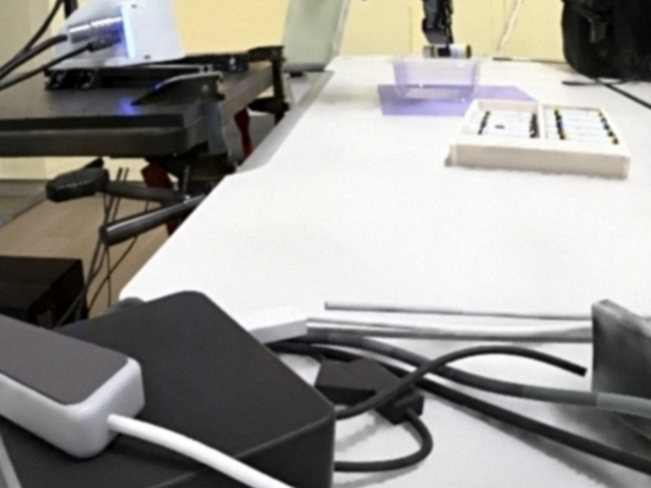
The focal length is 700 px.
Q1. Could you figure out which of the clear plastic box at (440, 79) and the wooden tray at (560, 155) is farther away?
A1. The clear plastic box.

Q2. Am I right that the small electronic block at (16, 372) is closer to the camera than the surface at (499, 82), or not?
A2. Yes.

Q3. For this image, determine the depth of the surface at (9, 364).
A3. Approx. 212 mm.

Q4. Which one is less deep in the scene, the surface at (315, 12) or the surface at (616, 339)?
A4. The surface at (616, 339).

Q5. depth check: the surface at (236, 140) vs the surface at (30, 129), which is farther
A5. The surface at (236, 140).

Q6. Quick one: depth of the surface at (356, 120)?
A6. Approx. 942 mm.

